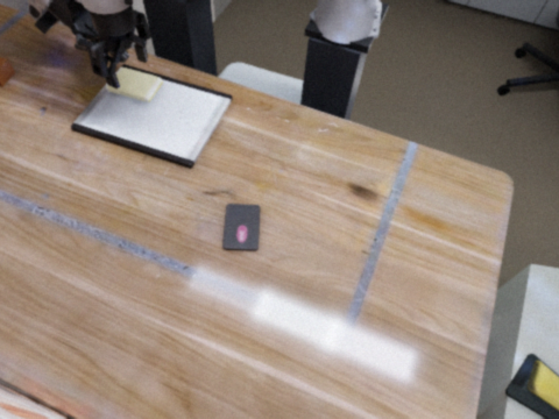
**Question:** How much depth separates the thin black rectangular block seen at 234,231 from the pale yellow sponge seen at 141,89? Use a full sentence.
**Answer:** The pale yellow sponge seen at 141,89 is farther from the camera than the thin black rectangular block seen at 234,231 by 151 millimetres.

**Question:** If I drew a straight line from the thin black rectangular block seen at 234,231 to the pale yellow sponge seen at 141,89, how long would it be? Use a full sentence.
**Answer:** The Euclidean distance from the thin black rectangular block seen at 234,231 to the pale yellow sponge seen at 141,89 measures 406 millimetres.

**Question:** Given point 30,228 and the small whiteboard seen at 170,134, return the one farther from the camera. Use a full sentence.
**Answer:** For point 30,228 versus the small whiteboard seen at 170,134, the deeper object is the small whiteboard seen at 170,134.

